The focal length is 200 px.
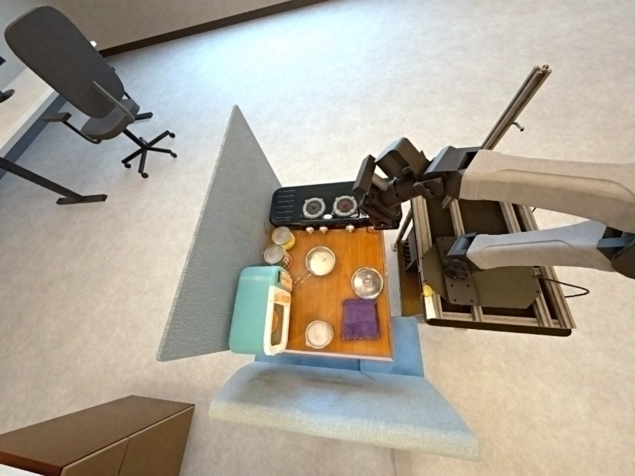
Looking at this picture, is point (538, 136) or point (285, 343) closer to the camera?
point (285, 343)

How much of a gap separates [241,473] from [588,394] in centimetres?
170.7

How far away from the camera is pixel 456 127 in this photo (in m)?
1.661

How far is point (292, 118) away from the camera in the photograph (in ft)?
6.887

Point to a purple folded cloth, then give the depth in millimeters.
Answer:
[359, 325], 574 millimeters

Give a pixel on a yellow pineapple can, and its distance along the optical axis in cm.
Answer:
(278, 236), 69.7 cm

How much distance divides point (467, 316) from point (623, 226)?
424mm

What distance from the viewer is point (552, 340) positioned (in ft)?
3.334

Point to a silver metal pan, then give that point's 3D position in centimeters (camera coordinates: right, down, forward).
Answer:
(317, 264), at (0.1, 9.1, 67.9)

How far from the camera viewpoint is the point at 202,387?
122.7 centimetres

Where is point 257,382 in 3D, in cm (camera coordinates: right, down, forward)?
(-17.0, 40.8, 56.5)

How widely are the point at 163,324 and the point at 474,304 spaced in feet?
5.995

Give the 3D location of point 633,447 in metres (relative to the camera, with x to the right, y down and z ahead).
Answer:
(1.315, 0.871, 0.835)

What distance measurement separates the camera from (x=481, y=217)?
690 millimetres

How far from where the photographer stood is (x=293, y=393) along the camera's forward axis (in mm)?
509

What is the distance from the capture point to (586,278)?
3.583 ft

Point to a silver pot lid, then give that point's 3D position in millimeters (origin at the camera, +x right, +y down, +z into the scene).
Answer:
(367, 287), at (154, 152, 618)

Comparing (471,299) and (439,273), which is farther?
(439,273)

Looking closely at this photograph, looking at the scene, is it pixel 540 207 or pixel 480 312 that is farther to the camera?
pixel 480 312

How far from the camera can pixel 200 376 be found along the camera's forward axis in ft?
4.115

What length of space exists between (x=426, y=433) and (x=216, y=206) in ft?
2.162
